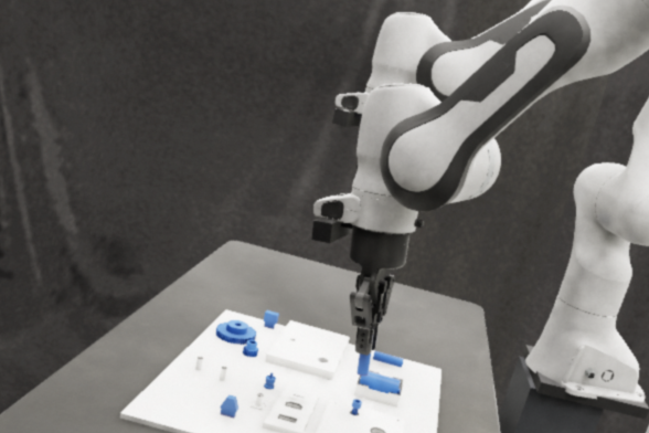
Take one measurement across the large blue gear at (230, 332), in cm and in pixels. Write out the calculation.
Real size ≈ 6.3 cm
Edges: (215, 332), (255, 332)
Apparent size = 255 − 215 = 40 px
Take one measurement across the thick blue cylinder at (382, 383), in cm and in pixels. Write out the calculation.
Real size ≈ 5.7 cm
Edges: (361, 377), (398, 388)
Apparent size = √((398 − 361)² + (388 − 377)²) = 39 px
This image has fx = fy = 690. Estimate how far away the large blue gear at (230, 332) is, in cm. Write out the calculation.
Distance = focal length × real size / apparent size = 690 × 6.3 / 40 = 108.7 cm
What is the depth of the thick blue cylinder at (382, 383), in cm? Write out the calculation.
Distance = focal length × real size / apparent size = 690 × 5.7 / 39 = 100.8 cm
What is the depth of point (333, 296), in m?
1.40
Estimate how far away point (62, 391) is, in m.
0.84
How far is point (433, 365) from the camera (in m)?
1.20
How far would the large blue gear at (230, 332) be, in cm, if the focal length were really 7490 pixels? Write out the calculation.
Distance = focal length × real size / apparent size = 7490 × 6.3 / 40 = 1179.7 cm
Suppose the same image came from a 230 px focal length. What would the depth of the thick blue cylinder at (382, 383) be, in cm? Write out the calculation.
Distance = focal length × real size / apparent size = 230 × 5.7 / 39 = 33.6 cm
